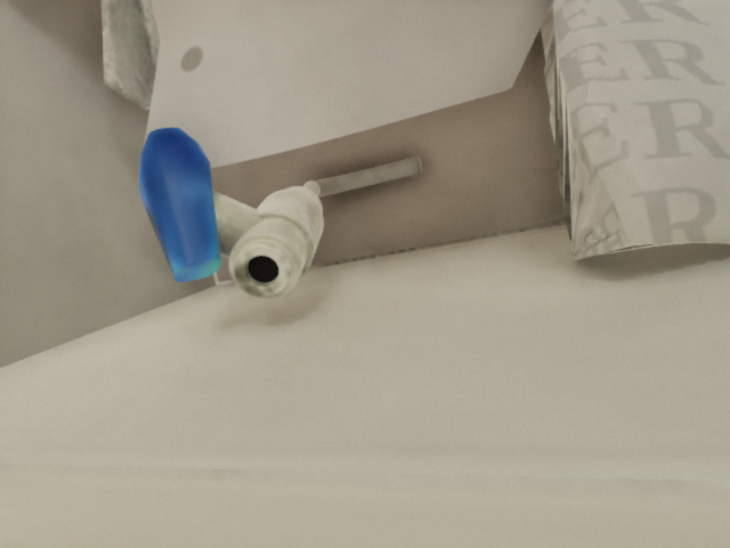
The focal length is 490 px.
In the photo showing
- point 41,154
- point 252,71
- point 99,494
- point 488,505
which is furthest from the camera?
point 41,154

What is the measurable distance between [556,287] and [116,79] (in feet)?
0.507

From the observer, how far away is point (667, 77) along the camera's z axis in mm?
82

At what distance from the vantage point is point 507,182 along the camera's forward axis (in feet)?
0.582

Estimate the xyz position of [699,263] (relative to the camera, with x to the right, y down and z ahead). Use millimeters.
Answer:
(60, -2, 88)

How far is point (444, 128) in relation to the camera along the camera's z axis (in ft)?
0.595

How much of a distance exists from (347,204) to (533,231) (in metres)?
0.074

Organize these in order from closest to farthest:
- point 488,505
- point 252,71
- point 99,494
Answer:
point 488,505
point 99,494
point 252,71

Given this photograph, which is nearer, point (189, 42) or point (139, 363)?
point (139, 363)

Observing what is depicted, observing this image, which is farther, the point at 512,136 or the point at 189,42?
the point at 512,136

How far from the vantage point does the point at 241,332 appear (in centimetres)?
11.8

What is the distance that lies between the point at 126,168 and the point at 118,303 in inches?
2.18

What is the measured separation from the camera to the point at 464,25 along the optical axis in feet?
0.397

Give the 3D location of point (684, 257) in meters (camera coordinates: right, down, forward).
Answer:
(0.061, -0.003, 0.094)

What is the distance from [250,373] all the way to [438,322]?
3.4 centimetres

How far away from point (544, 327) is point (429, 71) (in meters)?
0.079

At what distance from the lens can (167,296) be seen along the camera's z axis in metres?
0.208

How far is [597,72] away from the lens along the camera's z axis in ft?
0.270

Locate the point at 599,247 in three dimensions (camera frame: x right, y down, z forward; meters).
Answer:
(0.044, -0.005, 0.092)

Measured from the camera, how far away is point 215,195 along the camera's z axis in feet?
0.374

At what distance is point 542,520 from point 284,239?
0.078 metres

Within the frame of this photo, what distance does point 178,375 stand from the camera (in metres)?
0.094
